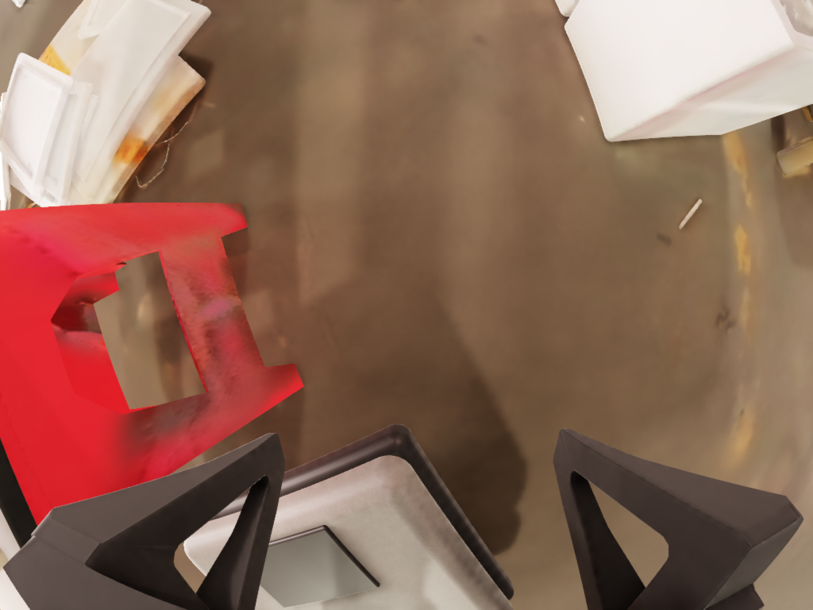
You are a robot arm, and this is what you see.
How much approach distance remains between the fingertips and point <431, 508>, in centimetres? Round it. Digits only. 27
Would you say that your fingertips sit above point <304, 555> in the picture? yes
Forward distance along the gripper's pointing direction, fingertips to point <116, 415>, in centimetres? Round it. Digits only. 10
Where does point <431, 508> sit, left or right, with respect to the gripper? right
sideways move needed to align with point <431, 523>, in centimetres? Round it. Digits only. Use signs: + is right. +3
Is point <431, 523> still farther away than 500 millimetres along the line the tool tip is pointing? no
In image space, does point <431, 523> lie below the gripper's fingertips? yes
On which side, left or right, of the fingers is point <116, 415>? left
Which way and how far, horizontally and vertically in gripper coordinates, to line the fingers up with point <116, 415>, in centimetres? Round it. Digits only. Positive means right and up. -25, -8
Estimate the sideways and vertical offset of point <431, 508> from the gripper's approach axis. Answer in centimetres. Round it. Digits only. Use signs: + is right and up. +3, -34
